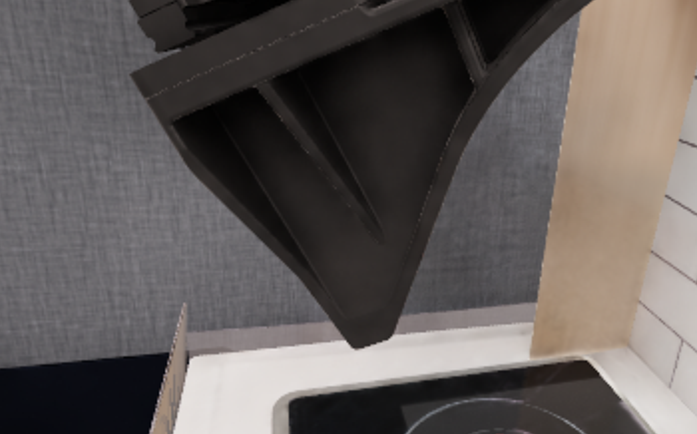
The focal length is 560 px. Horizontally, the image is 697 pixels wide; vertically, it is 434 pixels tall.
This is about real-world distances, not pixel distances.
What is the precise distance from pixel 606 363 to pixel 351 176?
284mm

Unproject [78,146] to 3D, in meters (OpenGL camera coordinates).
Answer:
(-0.154, 0.042, -0.394)

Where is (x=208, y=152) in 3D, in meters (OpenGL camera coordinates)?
(-0.027, 0.013, -0.129)

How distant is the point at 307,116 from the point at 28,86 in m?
0.309

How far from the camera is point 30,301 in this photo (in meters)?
0.427

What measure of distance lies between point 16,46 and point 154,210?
0.376 ft

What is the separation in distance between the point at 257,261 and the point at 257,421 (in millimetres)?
147

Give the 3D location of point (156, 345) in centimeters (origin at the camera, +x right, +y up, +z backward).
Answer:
(-12.8, -9.3, -44.9)

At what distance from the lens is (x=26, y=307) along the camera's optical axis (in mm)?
429

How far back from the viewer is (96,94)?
1.260 ft

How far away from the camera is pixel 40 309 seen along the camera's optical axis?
16.93 inches

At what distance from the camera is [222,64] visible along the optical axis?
0.113 metres

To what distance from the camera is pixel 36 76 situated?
1.240ft

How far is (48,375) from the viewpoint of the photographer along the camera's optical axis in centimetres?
44.1

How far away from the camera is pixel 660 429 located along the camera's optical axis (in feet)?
0.917

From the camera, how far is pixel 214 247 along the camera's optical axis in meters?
0.427
